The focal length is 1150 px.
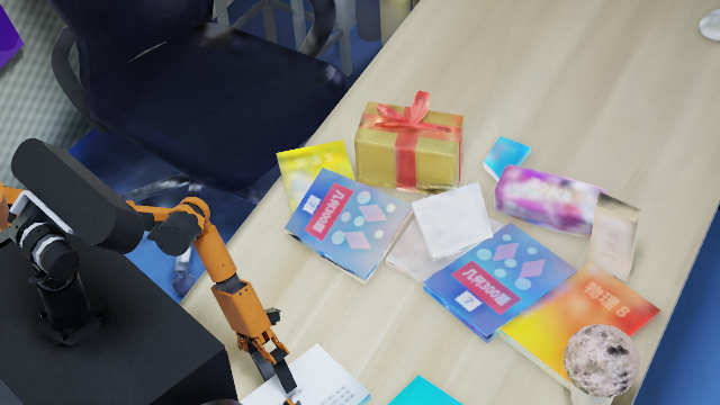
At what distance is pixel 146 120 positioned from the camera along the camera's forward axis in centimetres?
286.2

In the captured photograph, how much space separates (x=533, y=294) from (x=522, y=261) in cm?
7.9

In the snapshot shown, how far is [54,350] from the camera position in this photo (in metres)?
1.13

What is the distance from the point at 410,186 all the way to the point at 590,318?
46.2 centimetres

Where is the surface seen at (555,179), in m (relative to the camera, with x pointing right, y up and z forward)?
(0.374, 0.044, 2.210)

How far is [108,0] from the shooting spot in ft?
9.65

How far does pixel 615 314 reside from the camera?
202.9 centimetres

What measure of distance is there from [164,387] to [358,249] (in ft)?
3.58

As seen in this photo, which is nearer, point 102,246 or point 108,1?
point 102,246

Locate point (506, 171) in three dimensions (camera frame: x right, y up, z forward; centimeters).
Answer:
(28.5, 6.0, 223.5)

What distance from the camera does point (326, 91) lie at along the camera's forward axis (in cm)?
288.4

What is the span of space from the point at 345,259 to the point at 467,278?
231mm

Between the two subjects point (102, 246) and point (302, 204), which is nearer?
point (102, 246)

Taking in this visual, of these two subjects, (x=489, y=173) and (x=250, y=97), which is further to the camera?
(x=250, y=97)

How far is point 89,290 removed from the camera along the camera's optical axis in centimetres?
118.4

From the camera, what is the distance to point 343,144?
2389 mm

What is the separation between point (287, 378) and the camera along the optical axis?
185.5 centimetres
